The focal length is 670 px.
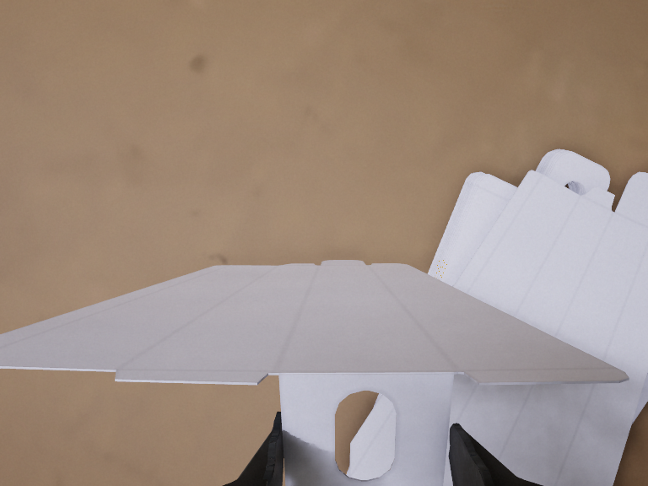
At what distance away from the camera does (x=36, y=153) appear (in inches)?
14.99

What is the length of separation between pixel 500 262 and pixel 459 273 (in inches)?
0.90

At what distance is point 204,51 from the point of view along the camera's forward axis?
388 millimetres

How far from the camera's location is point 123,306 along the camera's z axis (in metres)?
0.206

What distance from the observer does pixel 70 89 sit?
385 millimetres

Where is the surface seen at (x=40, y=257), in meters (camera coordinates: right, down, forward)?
(-0.158, 0.008, 0.375)

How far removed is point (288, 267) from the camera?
12.50 inches

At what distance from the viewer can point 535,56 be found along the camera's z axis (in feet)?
1.278

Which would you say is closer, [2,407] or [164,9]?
[2,407]

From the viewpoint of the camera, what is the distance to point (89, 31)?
15.30 inches

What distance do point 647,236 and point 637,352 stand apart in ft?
0.206

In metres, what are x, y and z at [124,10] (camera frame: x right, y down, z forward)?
(-0.116, -0.135, 0.390)

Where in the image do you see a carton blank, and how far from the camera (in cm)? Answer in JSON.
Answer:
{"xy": [228, 332], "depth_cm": 16.6}

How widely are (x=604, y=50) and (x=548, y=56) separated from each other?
1.30 inches

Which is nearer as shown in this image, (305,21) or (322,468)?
(322,468)

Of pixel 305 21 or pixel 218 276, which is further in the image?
pixel 305 21

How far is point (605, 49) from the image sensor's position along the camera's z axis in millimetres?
390

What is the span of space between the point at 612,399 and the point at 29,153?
1.140 ft
